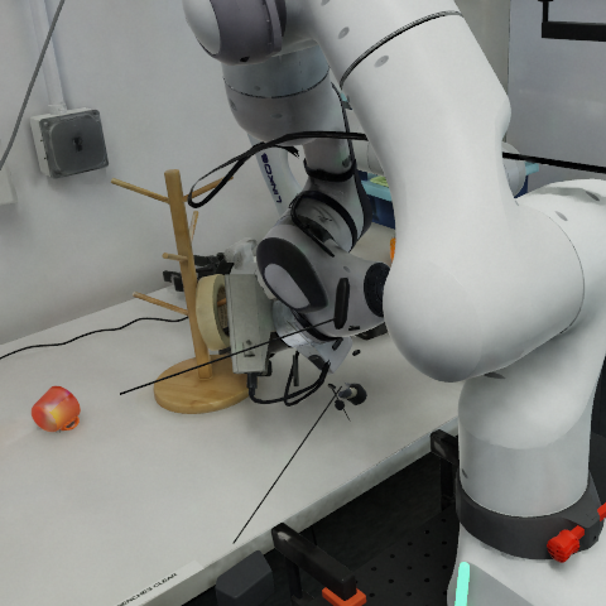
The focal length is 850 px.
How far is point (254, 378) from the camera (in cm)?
110.7
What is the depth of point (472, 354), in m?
0.569
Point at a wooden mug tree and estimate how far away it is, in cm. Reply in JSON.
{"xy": [178, 222], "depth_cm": 122.6}
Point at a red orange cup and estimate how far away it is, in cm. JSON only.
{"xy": [48, 414], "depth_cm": 122.2}
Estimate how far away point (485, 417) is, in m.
0.680
